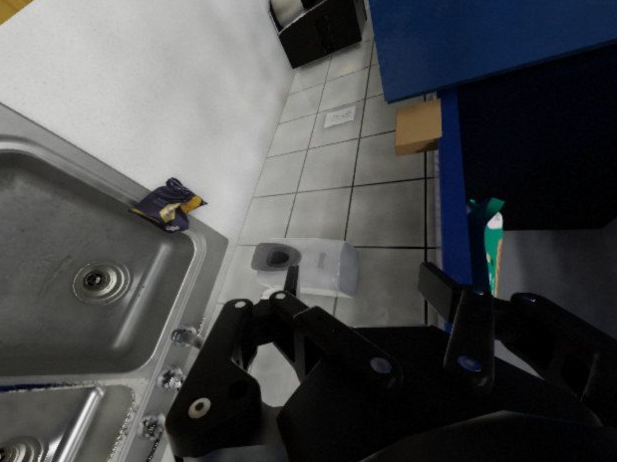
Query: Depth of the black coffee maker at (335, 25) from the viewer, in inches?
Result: 39.4 inches
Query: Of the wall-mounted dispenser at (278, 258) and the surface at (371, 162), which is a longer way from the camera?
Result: the surface at (371, 162)
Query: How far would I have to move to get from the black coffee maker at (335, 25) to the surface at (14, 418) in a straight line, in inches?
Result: 60.6 inches
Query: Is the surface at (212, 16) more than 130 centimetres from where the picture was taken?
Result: no
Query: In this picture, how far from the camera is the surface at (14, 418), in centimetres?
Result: 45.2 centimetres
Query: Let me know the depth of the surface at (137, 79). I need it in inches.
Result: 21.9 inches
